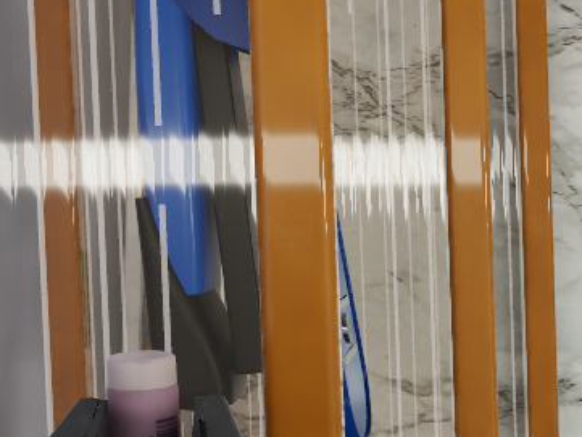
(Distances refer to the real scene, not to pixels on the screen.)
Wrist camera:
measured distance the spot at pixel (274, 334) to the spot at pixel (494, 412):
0.149 meters
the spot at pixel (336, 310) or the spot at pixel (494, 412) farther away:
the spot at pixel (494, 412)
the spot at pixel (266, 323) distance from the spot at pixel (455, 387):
0.145 meters
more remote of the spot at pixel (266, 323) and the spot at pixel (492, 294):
the spot at pixel (492, 294)
